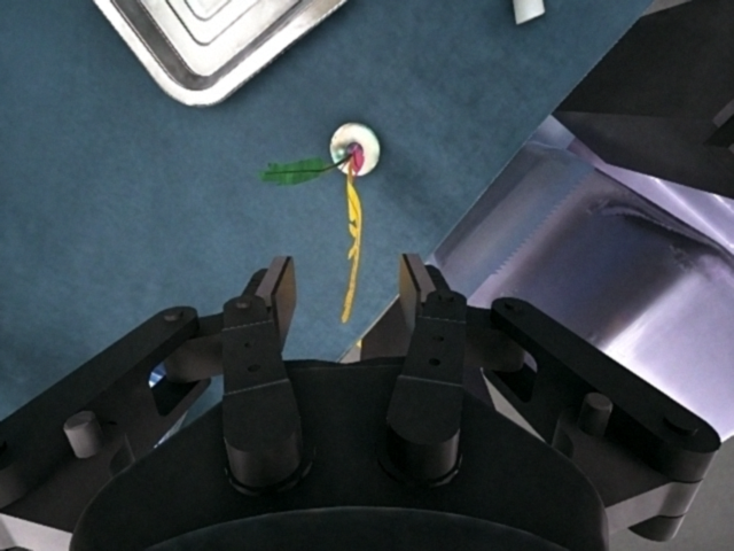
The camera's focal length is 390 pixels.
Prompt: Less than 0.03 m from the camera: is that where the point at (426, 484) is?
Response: No.

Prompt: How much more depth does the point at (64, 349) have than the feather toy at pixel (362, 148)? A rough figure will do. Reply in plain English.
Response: The distance from the camera to the point at (64, 349) exceeds that to the feather toy at pixel (362, 148) by 0.11 m.

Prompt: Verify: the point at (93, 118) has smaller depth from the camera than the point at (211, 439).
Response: No.

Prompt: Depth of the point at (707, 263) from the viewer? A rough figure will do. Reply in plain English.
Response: Relative to the camera, the point at (707, 263) sits at a depth of 0.33 m.

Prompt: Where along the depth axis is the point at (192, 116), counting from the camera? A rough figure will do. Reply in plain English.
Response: The camera sees the point at (192, 116) at a depth of 0.31 m.

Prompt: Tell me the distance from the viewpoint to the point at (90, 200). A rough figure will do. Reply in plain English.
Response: The z-distance from the camera to the point at (90, 200) is 0.34 m.

